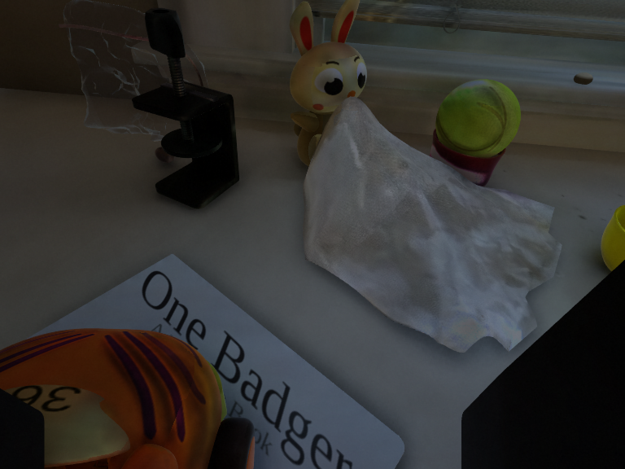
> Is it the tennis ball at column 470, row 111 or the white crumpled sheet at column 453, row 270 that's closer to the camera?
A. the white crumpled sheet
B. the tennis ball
A
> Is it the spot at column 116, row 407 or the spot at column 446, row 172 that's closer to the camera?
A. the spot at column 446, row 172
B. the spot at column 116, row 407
B
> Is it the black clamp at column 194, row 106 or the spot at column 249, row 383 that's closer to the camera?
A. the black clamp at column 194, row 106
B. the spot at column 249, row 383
B
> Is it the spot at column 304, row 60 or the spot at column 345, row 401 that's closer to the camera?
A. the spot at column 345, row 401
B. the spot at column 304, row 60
A
